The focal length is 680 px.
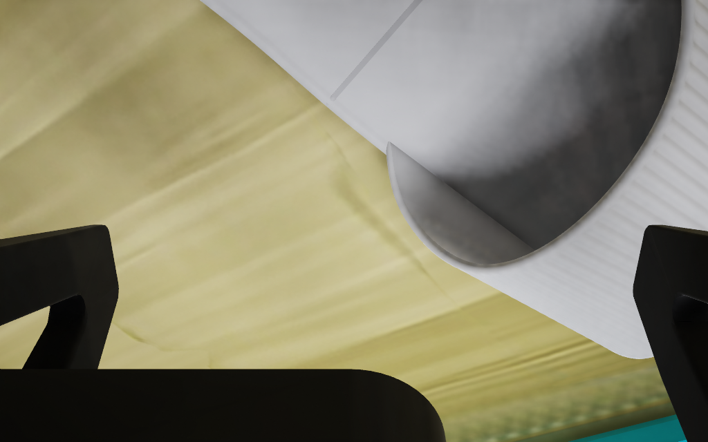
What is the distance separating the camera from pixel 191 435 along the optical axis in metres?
0.036

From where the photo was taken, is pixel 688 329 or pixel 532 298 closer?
pixel 688 329

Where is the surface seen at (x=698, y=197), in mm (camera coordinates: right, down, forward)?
(79, -5, 156)

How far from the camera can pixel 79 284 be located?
0.347 feet

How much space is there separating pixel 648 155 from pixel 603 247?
0.078 feet

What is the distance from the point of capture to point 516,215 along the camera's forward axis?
0.215m

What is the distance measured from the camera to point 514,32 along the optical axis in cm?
17.6

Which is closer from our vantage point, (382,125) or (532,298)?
(532,298)

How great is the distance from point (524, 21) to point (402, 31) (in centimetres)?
3.1

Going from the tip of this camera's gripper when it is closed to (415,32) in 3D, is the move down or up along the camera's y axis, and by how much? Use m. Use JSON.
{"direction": "up", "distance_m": 0.057}

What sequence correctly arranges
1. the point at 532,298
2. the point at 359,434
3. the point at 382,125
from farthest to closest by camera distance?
the point at 382,125, the point at 532,298, the point at 359,434

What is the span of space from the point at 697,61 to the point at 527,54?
4.6cm

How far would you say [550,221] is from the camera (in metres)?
0.214

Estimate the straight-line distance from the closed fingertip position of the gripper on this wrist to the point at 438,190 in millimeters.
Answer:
91

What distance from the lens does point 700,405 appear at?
0.332 ft

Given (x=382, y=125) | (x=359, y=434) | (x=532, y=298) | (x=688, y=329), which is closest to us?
(x=359, y=434)

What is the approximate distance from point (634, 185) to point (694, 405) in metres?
0.057

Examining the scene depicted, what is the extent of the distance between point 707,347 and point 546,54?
3.82 inches

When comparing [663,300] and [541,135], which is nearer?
[663,300]

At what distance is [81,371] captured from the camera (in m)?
0.040

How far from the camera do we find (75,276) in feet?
0.342

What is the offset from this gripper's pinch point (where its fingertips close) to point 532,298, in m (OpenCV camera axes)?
(0.042, 0.013, 0.056)

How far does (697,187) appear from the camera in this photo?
0.154m

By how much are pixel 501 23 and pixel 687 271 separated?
9.3 cm

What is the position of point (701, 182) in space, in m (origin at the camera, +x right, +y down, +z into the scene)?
(0.079, -0.009, 0.155)

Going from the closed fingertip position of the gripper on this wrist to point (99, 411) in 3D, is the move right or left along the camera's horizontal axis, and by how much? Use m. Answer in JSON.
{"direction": "left", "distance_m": 0.018}

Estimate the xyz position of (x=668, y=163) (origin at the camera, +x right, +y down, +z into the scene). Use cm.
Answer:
(6.8, -1.2, 14.7)
